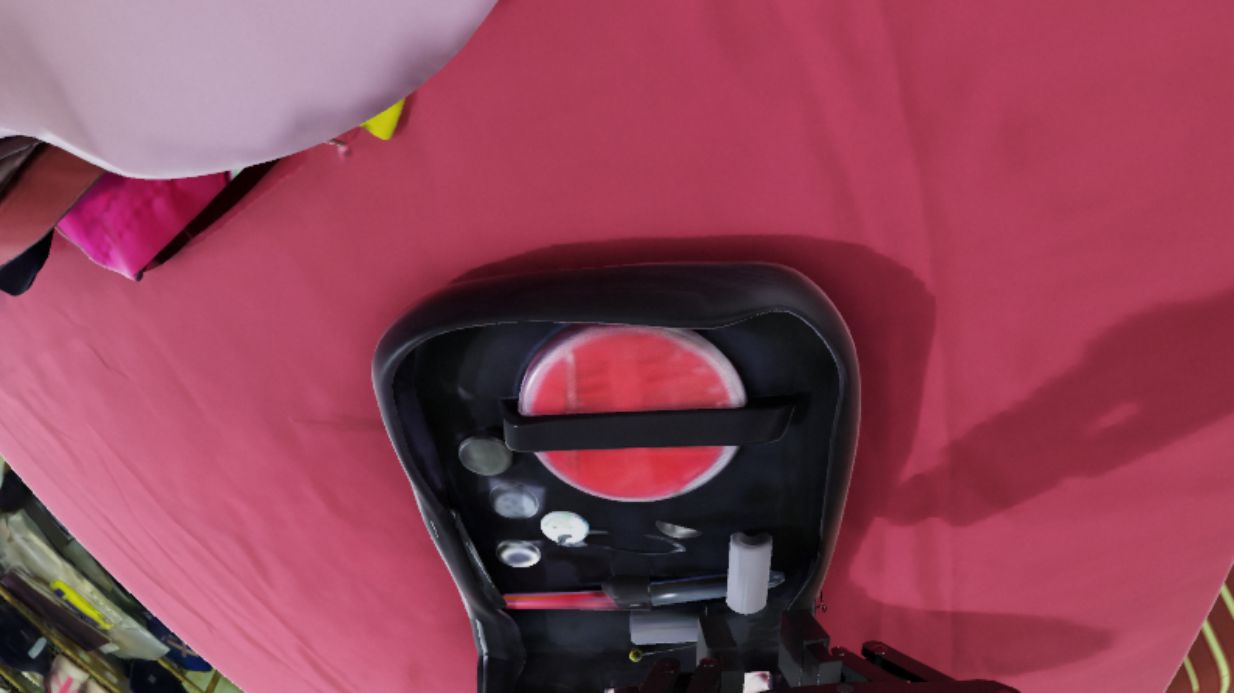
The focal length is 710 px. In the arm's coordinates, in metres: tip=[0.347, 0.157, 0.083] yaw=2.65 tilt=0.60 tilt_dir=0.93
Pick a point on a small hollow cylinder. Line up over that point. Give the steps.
Small hollow cylinder: at (751, 589)
Where the gripper would land: (750, 593)
Offset right in the picture: about 0.000 m
Offset up in the picture: about 0.001 m
Picture right, in the arm's axes = (cos(yaw), sin(yaw)) = (cos(2.65), sin(2.65)) = (-0.882, 0.472)
Picture up, in the arm's axes = (-sin(yaw), cos(yaw)) = (-0.472, -0.882)
Move = offset right * picture right + offset up * picture up = 0.000 * (-0.882, 0.472) + 0.001 * (-0.472, -0.882) = (0.000, -0.001) m
Goal = tip + move = (0.347, 0.157) + (0.000, -0.001) = (0.347, 0.156) m
Distance to move = sqrt(0.000^2 + (-0.001)^2) = 0.001 m
Lined up already (within 0.02 m)? 0.001 < 0.02, so yes
